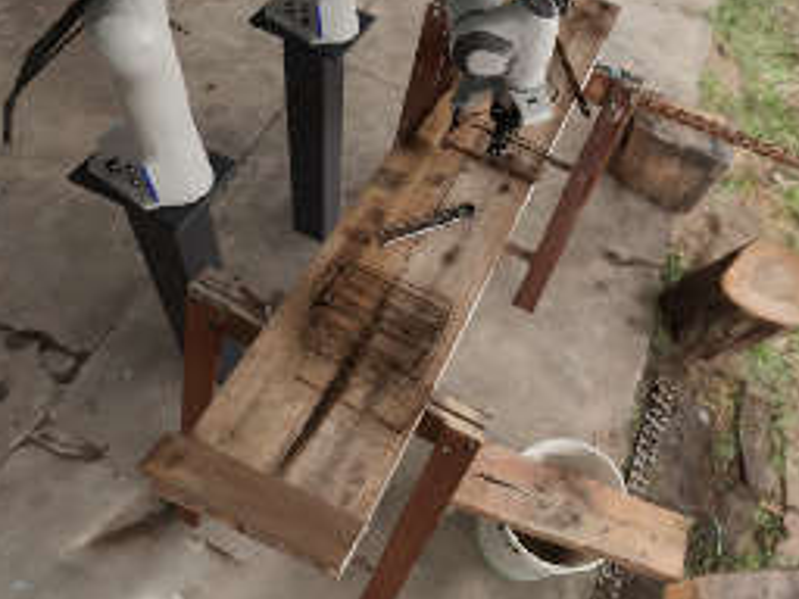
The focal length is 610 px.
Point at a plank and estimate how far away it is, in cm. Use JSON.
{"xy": [653, 541], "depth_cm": 133.3}
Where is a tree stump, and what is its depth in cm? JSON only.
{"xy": [744, 310], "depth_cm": 183.7}
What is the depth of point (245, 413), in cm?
96.3
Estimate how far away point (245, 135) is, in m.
2.238
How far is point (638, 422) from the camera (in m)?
1.977
